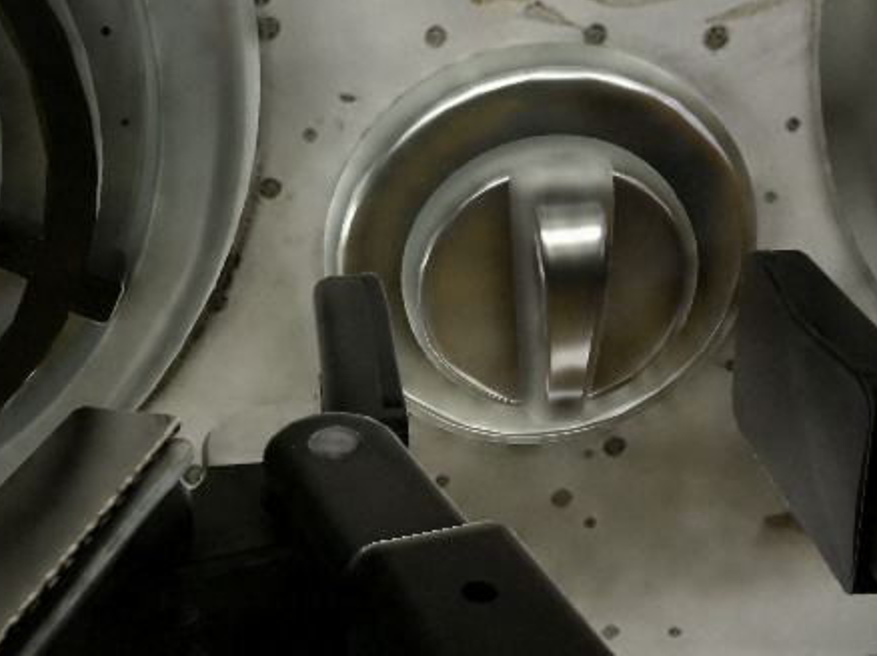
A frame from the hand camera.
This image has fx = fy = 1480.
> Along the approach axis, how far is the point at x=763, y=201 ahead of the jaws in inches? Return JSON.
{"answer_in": 0.7}
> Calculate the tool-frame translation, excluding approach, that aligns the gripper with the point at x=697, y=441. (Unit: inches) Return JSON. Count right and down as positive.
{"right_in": 1.0, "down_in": 1.0}
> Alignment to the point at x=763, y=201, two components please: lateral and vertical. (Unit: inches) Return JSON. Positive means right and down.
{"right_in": 1.1, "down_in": -0.4}
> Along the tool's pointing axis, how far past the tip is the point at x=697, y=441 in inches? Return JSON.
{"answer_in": 0.7}
